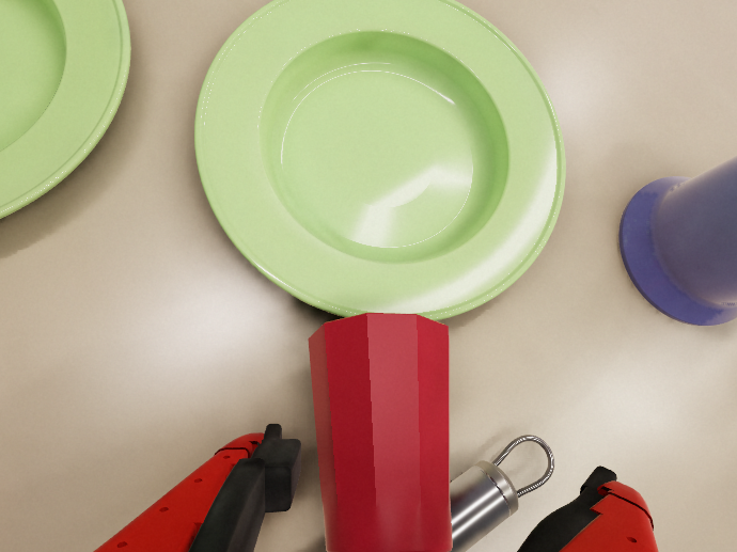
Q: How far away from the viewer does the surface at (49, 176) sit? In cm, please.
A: 13.9
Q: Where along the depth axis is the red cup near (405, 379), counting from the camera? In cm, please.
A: 11.9
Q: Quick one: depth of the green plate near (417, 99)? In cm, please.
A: 18.4
